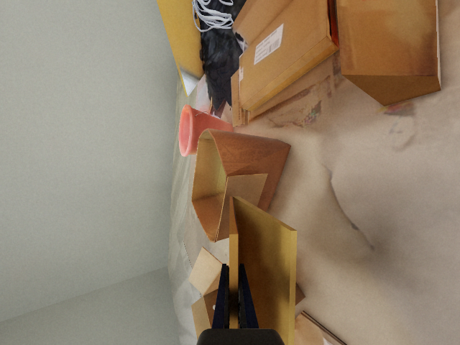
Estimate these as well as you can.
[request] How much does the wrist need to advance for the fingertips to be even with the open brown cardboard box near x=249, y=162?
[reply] About 24.7 centimeters, forward only.
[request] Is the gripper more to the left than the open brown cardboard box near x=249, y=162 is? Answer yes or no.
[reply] Yes
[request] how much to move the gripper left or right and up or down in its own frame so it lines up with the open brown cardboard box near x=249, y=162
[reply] It's 4.9 centimeters to the right and 13.3 centimeters up in the gripper's frame.
